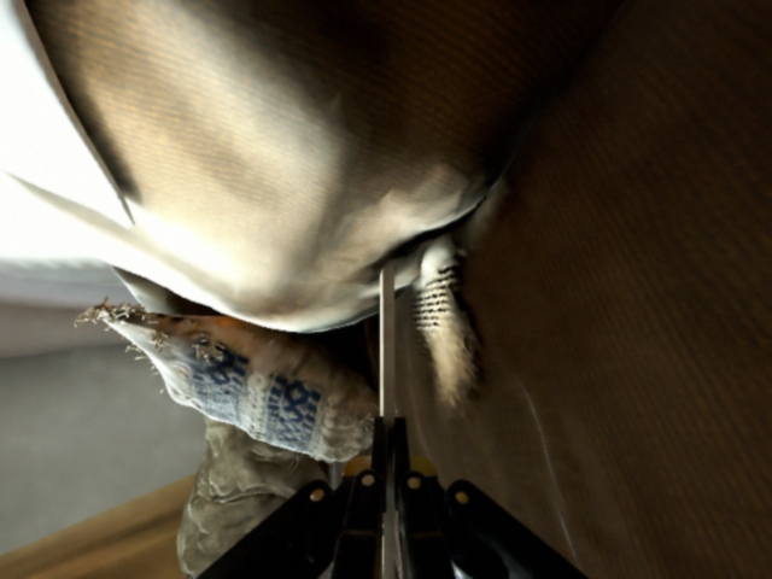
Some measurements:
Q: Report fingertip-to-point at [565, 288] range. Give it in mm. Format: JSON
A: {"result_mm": 136}
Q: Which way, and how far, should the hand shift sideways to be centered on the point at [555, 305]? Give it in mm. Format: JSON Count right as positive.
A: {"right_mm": 104}
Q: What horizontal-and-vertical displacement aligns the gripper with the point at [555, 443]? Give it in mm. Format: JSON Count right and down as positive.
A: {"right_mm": 104, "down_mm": 14}
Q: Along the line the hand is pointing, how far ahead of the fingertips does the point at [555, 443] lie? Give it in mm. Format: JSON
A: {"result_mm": 8}
